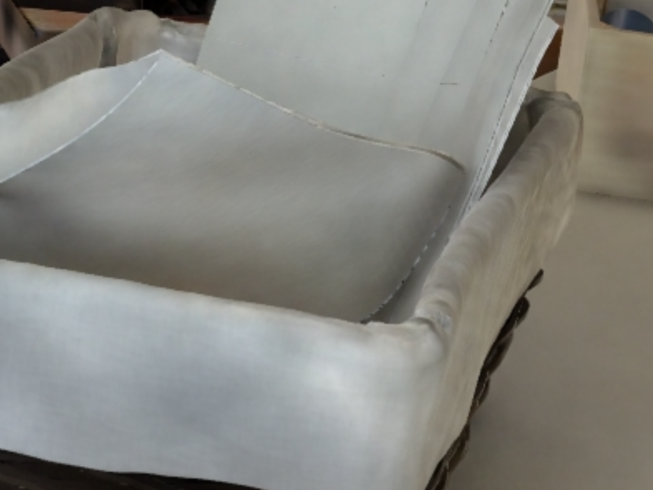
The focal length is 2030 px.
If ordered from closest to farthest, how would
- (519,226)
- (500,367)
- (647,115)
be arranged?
(519,226) < (500,367) < (647,115)

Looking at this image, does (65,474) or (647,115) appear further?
(647,115)

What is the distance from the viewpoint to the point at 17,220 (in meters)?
0.444

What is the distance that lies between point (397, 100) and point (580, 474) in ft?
0.361

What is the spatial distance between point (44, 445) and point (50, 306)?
34mm

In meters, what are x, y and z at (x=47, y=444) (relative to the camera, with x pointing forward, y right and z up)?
(0.419, -0.057, -0.041)

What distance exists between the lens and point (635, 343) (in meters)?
0.621

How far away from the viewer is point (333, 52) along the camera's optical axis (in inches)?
21.59

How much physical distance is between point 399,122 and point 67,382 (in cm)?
15.4

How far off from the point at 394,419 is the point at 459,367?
0.039 metres

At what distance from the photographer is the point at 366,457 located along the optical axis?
0.399 meters

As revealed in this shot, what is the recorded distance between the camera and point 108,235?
0.447 m

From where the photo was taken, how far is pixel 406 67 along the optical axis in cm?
53.9

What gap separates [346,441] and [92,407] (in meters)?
0.053

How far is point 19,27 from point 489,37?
45.6 cm

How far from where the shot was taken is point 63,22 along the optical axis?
92.8 cm

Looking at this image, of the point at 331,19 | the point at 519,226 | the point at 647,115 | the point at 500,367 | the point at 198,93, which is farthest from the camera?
the point at 647,115

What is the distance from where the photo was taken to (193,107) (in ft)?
1.333

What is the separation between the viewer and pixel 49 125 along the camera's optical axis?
43.1 cm

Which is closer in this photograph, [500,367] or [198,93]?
[198,93]

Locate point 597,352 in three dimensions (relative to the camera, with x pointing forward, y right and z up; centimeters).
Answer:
(61.1, 8.2, -3.3)

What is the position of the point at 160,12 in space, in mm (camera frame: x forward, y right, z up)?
(955, -78, 109)

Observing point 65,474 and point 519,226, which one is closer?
point 65,474
